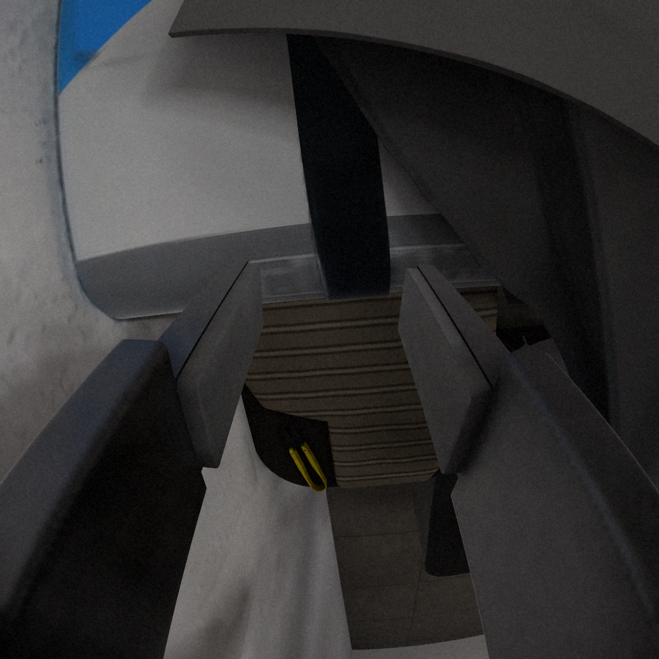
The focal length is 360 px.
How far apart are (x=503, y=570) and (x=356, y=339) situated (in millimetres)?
303

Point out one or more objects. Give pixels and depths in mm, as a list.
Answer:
- yellow thread snips (313, 460): 389 mm

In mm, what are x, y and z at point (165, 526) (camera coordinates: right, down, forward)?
(-20, 24, 37)

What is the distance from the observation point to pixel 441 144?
0.108 metres

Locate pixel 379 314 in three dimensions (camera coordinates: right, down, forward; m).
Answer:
(0.046, -0.014, 0.326)

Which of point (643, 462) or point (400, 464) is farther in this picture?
point (400, 464)

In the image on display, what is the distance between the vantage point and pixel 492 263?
4.69 inches

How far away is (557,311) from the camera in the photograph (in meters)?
0.121

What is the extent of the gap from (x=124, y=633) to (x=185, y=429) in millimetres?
29

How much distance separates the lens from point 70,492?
0.021 m

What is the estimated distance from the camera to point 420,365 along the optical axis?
0.070 metres

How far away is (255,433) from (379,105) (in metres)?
0.359

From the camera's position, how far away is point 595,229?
0.099 metres

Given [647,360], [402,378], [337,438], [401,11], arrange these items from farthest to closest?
[337,438], [402,378], [647,360], [401,11]

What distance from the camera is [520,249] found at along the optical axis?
4.59 inches

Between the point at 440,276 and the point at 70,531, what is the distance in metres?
0.080

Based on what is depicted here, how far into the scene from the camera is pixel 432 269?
8.3 centimetres

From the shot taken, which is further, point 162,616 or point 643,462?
point 643,462
